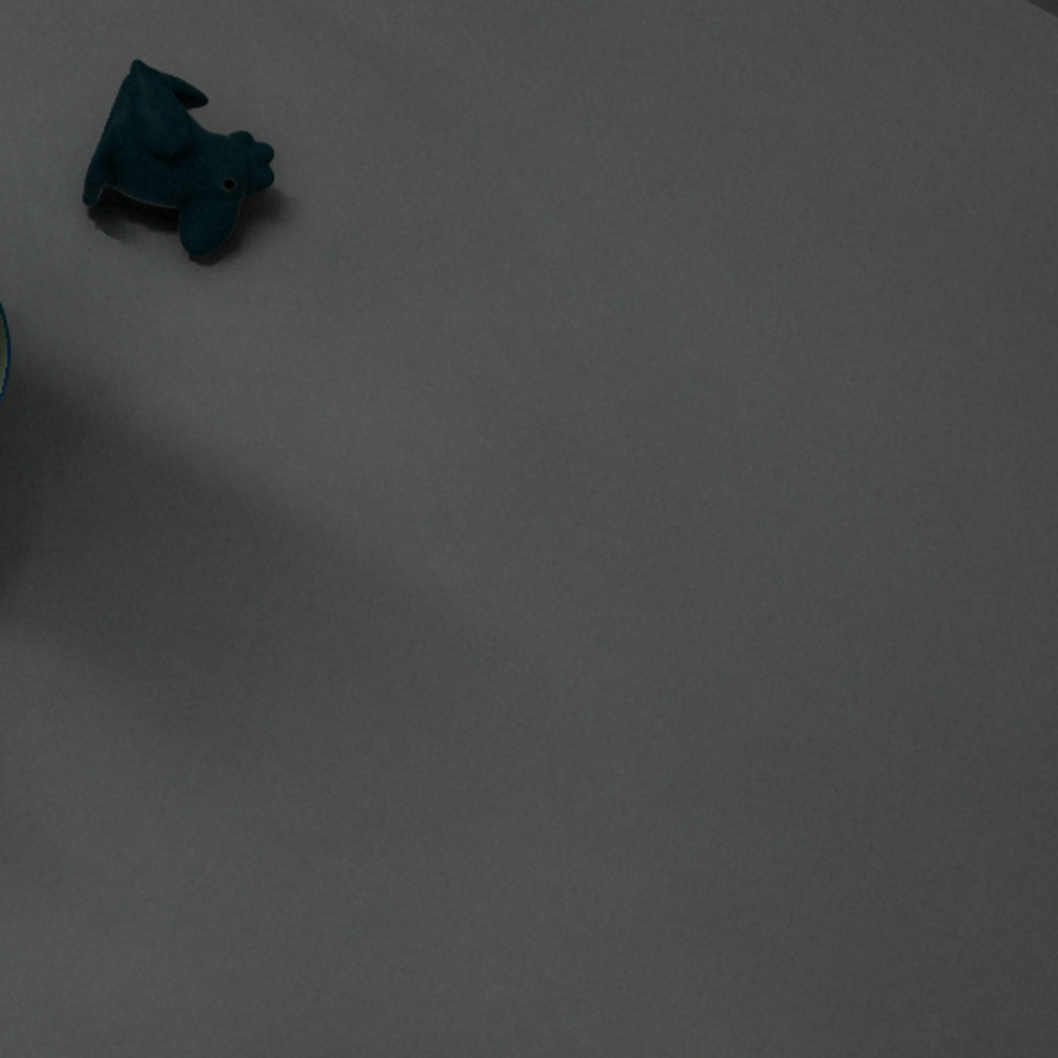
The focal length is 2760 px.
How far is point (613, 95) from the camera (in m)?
1.240
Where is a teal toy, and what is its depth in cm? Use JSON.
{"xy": [212, 190], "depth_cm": 115.0}
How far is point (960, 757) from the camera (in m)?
1.060
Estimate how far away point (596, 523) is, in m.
1.107
